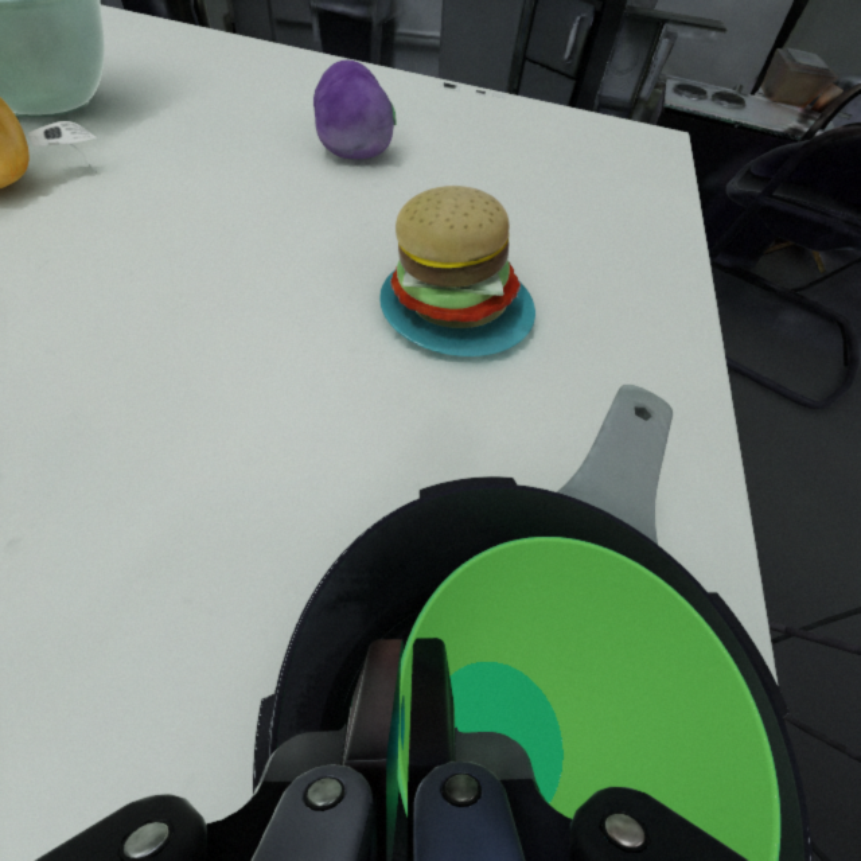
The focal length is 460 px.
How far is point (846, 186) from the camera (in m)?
1.218
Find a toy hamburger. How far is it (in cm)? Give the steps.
Location: (462, 221)
Opposite edges: (395, 223), (509, 223)
Apparent size = 509 - 395 = 114 px
Actual size ~ 6.5 cm
Depth = focal length * actual size / apparent size = 460 * 6.5 / 114 = 26.2 cm
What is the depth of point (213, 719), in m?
0.162
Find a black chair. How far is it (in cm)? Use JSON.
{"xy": [794, 207], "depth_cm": 116.6}
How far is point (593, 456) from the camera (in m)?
0.156
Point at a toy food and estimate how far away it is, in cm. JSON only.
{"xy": [475, 276], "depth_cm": 26.0}
